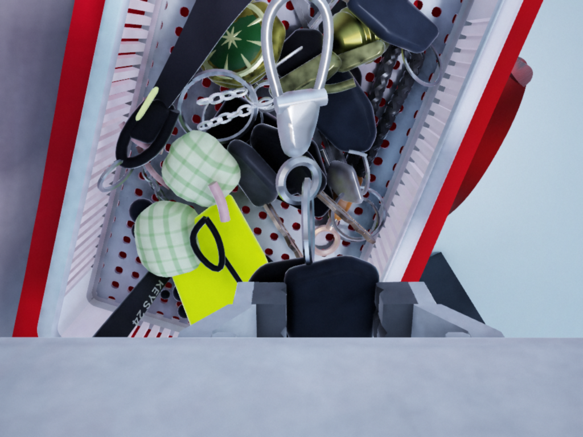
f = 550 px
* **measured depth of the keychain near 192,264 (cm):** 24.9
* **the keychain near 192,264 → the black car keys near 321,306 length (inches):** 4.1
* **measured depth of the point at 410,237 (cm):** 23.6
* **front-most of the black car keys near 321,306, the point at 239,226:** black car keys near 321,306
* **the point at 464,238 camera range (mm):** 910
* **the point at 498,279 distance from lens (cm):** 92.9
